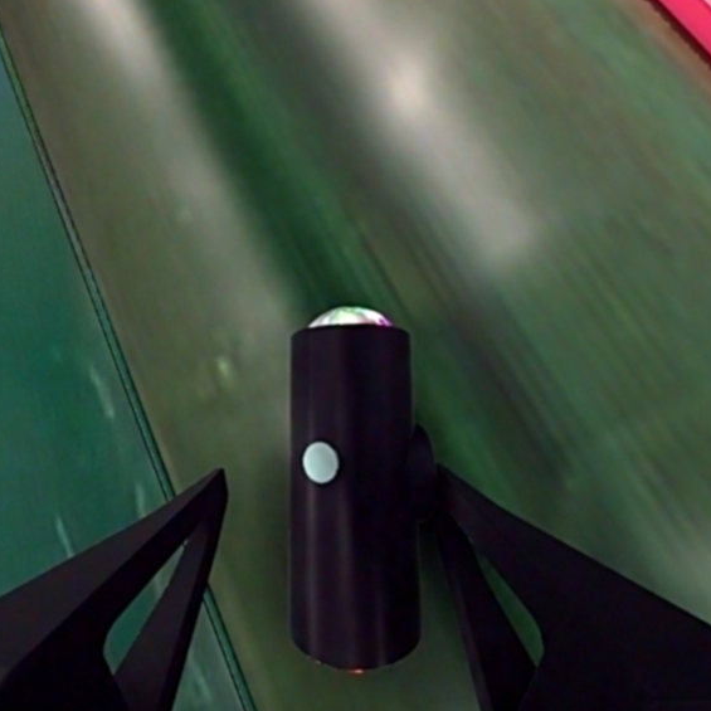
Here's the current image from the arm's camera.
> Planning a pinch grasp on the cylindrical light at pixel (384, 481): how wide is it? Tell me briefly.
The span of the cylindrical light at pixel (384, 481) from edge to edge is 0.046 m.
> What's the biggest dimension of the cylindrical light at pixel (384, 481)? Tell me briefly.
The maximum extent of the cylindrical light at pixel (384, 481) is roughly 0.102 m.
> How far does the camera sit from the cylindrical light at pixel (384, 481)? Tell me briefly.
From the lens, the cylindrical light at pixel (384, 481) is about 0.098 m away.
